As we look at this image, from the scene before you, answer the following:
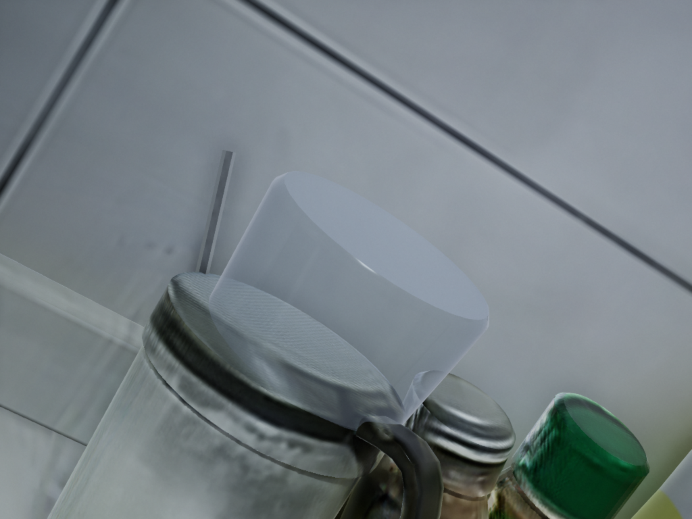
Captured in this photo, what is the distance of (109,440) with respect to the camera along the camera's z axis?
29.8 centimetres

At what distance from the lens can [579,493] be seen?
34.3cm

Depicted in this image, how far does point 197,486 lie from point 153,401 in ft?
0.082

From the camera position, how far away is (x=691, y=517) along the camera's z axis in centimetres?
34.2

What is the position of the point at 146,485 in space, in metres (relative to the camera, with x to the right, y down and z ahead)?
(-0.053, 0.060, 0.289)

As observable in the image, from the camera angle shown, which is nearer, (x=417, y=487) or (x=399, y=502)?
(x=417, y=487)

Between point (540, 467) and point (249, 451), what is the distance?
11.0cm

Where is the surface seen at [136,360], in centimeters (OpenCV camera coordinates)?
(-5.8, 2.8, 30.1)

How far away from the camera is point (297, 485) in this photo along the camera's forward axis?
0.959 feet

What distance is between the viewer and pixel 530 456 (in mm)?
355

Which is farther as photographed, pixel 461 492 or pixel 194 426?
pixel 461 492

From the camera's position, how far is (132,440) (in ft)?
0.957

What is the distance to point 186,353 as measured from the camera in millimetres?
282

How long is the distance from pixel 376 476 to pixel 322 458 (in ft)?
0.127

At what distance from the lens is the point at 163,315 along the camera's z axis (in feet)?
0.955

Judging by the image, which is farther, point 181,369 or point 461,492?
point 461,492
